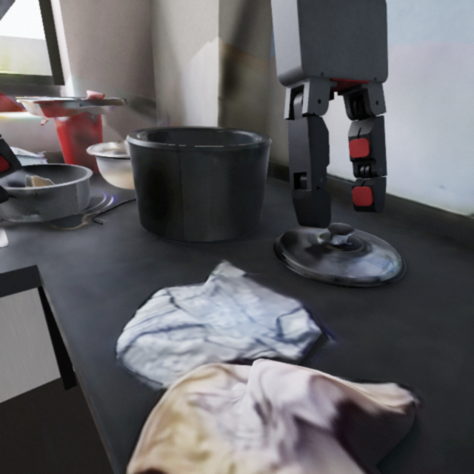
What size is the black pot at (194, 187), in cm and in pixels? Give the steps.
True size: about 21.3 cm
Opposite edges: (134, 183), (265, 183)
Apparent size = 265 - 134 = 131 px
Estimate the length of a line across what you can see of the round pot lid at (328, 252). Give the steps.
True size: about 19.2 cm
Opposite edges: (274, 241), (405, 268)
Apparent size = sqrt((405 - 274)^2 + (268 - 241)^2) = 134 px
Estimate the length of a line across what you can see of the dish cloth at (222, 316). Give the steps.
True size: about 20.4 cm
Opposite edges: (122, 330), (307, 306)
Apparent size = sqrt((307 - 122)^2 + (330 - 306)^2) = 187 px
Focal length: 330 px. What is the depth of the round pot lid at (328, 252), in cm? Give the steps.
Depth = focal length * true size / apparent size = 330 * 19.2 / 134 = 47.3 cm
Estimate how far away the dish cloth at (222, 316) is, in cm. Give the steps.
Depth = focal length * true size / apparent size = 330 * 20.4 / 187 = 36.0 cm
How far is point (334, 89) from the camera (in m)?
0.47
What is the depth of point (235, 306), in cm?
37.8
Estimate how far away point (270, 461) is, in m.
0.21
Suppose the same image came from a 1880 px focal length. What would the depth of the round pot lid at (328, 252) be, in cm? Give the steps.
Depth = focal length * true size / apparent size = 1880 * 19.2 / 134 = 269.4 cm
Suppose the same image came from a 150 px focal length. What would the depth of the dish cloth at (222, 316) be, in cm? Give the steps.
Depth = focal length * true size / apparent size = 150 * 20.4 / 187 = 16.4 cm
